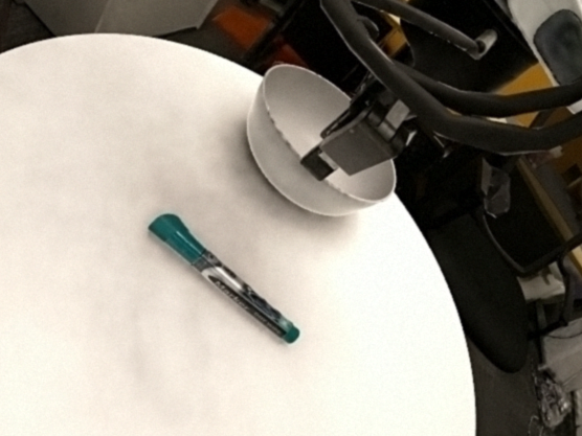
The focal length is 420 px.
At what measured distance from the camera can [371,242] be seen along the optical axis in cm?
46.0

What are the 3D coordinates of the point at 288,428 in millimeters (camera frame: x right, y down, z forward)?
(0, 150, 273)

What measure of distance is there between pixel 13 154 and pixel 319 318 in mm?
273

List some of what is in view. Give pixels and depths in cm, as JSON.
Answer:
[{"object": "teal marker", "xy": [272, 321], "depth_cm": 29.9}]

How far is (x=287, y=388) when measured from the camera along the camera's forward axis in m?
0.291

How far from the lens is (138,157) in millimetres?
315

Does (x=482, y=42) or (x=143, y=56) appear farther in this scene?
(x=143, y=56)

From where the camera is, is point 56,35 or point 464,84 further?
point 56,35

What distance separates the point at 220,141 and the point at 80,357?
241 millimetres

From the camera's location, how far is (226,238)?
331 mm

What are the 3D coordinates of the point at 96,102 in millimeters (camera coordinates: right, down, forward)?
(-162, -95, 314)

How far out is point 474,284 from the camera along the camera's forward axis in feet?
3.615

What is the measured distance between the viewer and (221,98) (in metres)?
0.426

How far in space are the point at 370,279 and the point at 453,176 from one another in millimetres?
1845

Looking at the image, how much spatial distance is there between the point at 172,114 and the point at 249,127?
0.073 m

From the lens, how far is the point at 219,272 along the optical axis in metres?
0.288

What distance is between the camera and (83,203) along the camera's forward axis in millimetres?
263

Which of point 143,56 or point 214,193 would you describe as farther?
point 143,56
